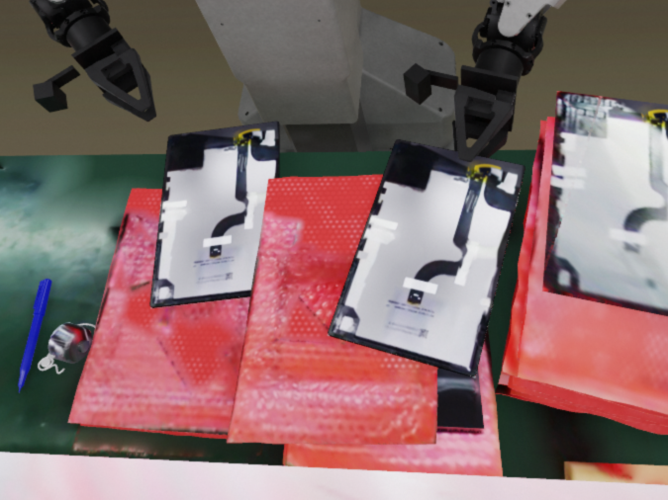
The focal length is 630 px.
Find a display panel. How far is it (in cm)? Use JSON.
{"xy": [418, 249], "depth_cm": 66.8}
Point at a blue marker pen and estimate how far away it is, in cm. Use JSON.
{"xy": [45, 284], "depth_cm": 79.0}
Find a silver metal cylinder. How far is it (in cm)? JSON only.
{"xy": [72, 349], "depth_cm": 72.2}
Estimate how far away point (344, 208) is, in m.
0.709
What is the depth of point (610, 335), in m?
0.580
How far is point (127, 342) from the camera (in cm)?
72.0
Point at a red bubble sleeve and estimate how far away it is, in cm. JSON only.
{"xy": [314, 385], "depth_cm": 61.7}
